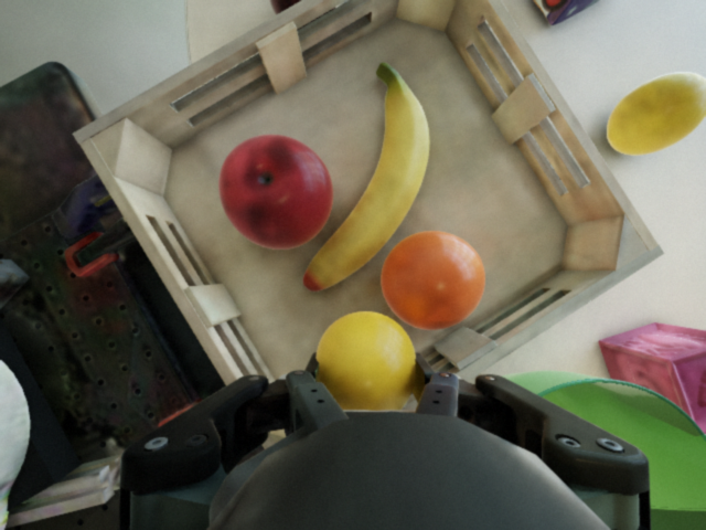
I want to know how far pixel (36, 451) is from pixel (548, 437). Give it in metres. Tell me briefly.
I'd say 0.352 m.
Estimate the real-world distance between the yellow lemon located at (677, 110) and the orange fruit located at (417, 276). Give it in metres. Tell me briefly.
That's roughly 0.229 m.
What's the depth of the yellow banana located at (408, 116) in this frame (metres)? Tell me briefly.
0.205 m or so.
